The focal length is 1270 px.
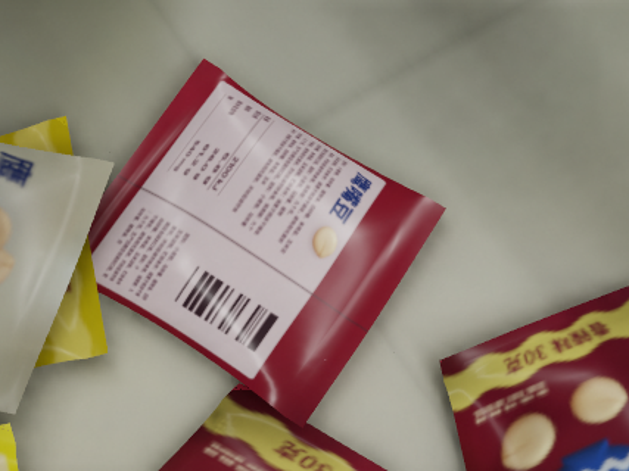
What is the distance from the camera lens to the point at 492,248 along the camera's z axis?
0.507 metres

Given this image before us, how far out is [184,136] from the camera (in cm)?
49.8

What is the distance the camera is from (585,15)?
55.3 cm

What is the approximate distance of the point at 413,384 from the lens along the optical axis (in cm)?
48.3

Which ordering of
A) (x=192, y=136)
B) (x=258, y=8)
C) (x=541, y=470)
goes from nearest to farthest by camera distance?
(x=541, y=470) < (x=192, y=136) < (x=258, y=8)

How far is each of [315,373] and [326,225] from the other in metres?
0.057

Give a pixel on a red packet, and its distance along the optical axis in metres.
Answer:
(214, 180), 0.485 metres

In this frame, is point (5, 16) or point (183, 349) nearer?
point (183, 349)

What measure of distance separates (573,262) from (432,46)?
0.110 meters

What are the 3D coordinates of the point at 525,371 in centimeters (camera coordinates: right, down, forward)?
(7.9, 5.1, 47.3)

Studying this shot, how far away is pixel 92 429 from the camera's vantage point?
46.4cm

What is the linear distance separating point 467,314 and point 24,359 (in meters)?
0.171

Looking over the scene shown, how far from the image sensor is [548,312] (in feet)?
1.639

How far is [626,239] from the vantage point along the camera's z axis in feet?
1.690

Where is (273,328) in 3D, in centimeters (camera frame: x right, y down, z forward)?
(-1.5, 3.5, 47.0)

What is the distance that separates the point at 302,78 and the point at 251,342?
0.122 metres

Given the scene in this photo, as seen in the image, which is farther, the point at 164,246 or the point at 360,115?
the point at 360,115

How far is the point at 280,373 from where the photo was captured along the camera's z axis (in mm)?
468
